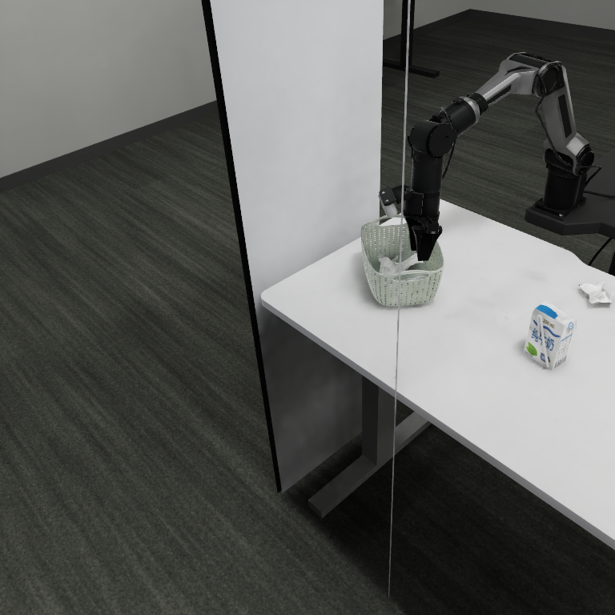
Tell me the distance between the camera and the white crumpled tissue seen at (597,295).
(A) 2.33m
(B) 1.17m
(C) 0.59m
(B)

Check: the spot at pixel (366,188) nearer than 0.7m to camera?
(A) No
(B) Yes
(A)

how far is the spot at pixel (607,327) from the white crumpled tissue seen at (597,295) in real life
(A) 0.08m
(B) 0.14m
(A)

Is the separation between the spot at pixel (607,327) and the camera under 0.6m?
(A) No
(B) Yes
(A)

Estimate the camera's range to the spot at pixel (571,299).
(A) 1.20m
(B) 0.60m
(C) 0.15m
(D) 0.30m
(A)

